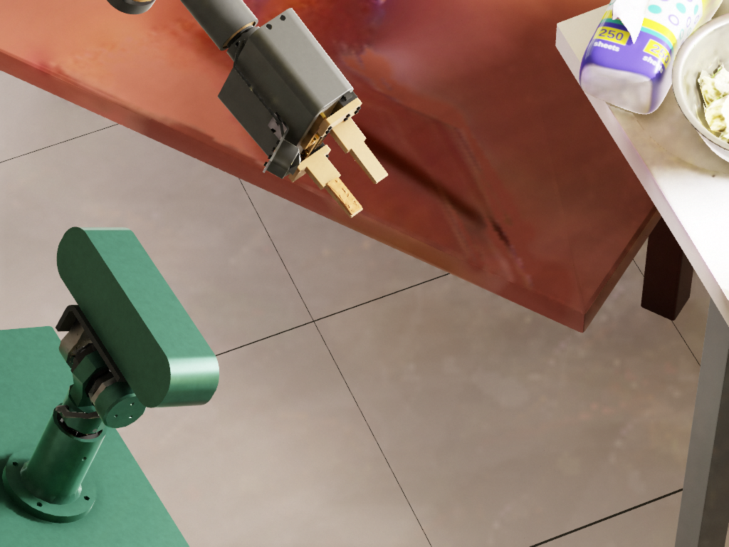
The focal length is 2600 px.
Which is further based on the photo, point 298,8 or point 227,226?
point 227,226

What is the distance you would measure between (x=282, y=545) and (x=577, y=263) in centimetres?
64.2

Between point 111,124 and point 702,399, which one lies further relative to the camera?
point 111,124

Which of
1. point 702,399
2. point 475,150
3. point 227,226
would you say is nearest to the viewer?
point 702,399

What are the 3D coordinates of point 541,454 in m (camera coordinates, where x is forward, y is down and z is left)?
(3.281, 0.229, -0.223)

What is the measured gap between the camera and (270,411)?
10.924 feet

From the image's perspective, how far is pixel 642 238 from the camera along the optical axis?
2.823m

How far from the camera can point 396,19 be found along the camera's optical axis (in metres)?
3.000

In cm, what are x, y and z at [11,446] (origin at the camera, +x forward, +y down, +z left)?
(186.5, 12.4, 25.3)

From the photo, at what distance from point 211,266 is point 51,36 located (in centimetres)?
57.1

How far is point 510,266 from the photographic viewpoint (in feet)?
9.105

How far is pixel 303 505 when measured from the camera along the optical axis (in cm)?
324.1

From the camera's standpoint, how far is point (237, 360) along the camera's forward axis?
338.0 cm

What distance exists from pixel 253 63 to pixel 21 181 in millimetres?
1423

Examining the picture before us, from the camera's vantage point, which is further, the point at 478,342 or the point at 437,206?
the point at 478,342

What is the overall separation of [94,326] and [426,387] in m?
1.615

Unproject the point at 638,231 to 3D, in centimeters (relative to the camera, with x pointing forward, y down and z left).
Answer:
(280.4, -4.6, -29.5)

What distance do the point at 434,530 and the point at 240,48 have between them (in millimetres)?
1132

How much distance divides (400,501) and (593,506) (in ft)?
0.787

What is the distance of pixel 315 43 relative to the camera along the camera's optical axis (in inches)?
86.09

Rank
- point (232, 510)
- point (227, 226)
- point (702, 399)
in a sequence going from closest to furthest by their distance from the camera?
point (702, 399) < point (232, 510) < point (227, 226)

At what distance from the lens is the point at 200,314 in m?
3.427

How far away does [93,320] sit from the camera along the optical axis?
175.9cm
